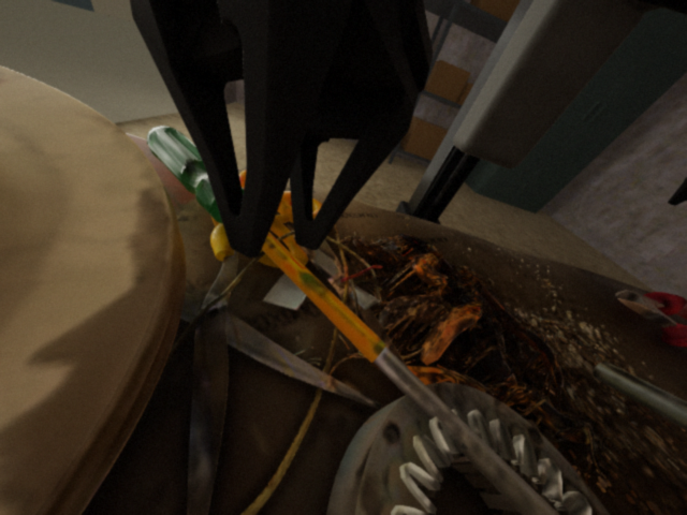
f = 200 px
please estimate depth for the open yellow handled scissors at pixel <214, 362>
3.3 inches

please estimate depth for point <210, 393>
3.0 inches

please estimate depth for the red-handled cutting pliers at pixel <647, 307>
8.1 inches

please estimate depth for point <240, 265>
5.3 inches

